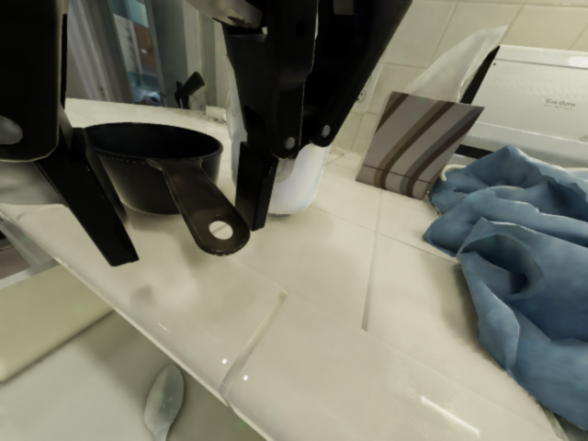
Input: quick q: the plastic spoon at pixel (x=157, y=408) under 36 cm from the cam? True or false?
Output: true
Input: How far into the scene is the striped tissue box at pixel (x=401, y=144), counting from the camera? A rough figure will do.
Output: From the viewpoint of this photo, the striped tissue box at pixel (x=401, y=144) is 26 cm away.
Input: what is distance of the spot at (x=513, y=43) to the camera
A rough figure will do.
Output: From where the picture was taken, the spot at (x=513, y=43) is about 37 cm away.
Input: Which is at less depth: the spot at (x=20, y=21) or the spot at (x=279, y=352)?
Output: Looking at the spot at (x=20, y=21) and the spot at (x=279, y=352), what sits nearer the lens is the spot at (x=20, y=21).
Input: how far away is the spot at (x=20, y=21) from the plastic spoon at pixel (x=157, y=408)
A rough figure will do.
Output: The distance of the plastic spoon at pixel (x=157, y=408) from the spot at (x=20, y=21) is about 26 cm.
Input: Say the depth of the spot at (x=525, y=352). A rough figure will do.
Output: The picture puts the spot at (x=525, y=352) at a depth of 9 cm.
